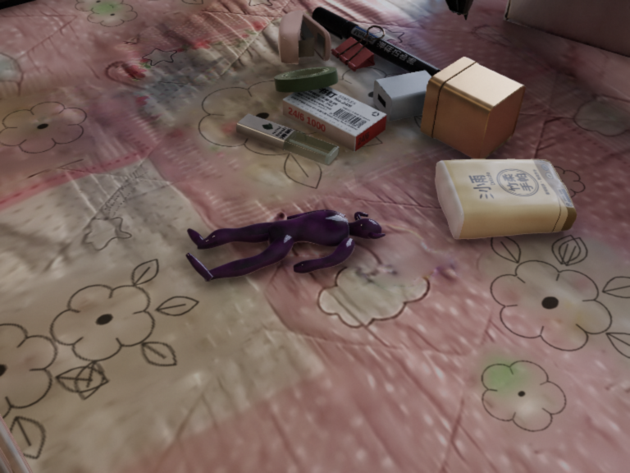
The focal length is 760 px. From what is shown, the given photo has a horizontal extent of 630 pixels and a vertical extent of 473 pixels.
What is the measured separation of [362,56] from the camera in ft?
2.01

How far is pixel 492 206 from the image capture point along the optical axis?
45.5 centimetres

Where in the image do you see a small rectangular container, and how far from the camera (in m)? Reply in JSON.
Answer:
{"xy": [313, 145], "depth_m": 0.522}

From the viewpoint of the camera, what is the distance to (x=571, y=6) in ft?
2.09

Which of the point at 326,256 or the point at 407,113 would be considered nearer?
the point at 326,256

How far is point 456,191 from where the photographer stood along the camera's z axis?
46.5cm

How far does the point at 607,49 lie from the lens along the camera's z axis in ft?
2.11

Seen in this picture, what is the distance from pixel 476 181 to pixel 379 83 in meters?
0.13

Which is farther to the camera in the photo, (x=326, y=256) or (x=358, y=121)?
(x=358, y=121)

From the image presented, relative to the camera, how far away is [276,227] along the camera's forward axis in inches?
17.89

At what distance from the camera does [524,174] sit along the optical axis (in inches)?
18.88

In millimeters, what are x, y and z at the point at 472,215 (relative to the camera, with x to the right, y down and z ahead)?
(94, -13, 452)

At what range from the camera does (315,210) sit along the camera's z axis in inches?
18.58

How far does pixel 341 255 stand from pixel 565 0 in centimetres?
34.7

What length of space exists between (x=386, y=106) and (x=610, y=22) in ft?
0.73

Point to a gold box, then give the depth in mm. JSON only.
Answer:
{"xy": [464, 116], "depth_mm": 510}

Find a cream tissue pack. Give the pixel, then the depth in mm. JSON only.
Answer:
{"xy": [467, 205], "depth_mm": 456}

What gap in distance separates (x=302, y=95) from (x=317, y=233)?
147 mm

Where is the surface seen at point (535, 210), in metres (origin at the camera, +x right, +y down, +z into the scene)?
(0.133, -0.016, 0.457)

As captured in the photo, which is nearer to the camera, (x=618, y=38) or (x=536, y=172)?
(x=536, y=172)
